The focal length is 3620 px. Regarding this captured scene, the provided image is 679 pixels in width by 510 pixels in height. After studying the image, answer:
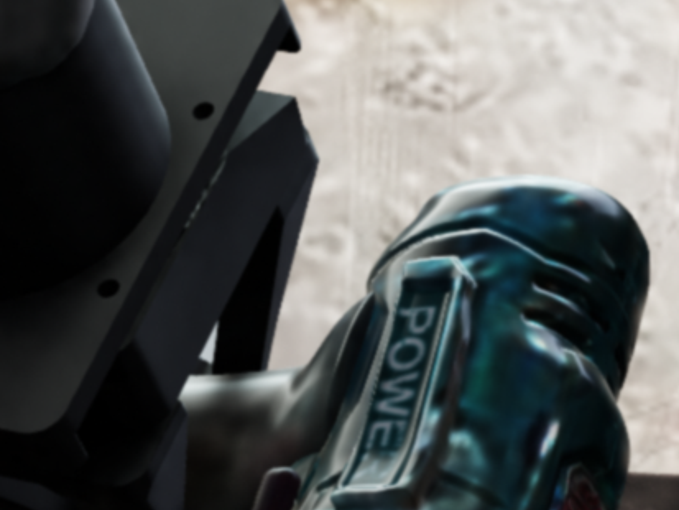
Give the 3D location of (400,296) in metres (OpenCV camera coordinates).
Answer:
(0.011, 0.008, 0.665)

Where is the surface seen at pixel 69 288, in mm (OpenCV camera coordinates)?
(-46, 6, 618)

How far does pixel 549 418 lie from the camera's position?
643 mm

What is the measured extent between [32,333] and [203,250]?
40 millimetres

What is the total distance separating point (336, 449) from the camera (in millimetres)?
651

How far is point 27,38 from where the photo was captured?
0.581 m

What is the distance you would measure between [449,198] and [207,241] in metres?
0.061

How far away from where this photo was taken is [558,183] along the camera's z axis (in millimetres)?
677

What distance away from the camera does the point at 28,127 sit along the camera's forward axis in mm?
594

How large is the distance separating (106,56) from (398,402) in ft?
0.289

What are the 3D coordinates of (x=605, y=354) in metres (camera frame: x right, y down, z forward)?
(0.049, 0.018, 0.669)

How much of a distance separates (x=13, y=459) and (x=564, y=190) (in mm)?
125

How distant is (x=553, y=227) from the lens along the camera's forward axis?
0.669 meters

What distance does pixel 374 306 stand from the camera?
67.8 cm

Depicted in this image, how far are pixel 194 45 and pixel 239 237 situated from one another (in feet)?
0.115

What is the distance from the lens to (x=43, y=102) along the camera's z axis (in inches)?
23.36

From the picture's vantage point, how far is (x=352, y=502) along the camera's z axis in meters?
0.633

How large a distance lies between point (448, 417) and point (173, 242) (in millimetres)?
58

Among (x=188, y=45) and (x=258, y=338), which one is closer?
(x=188, y=45)
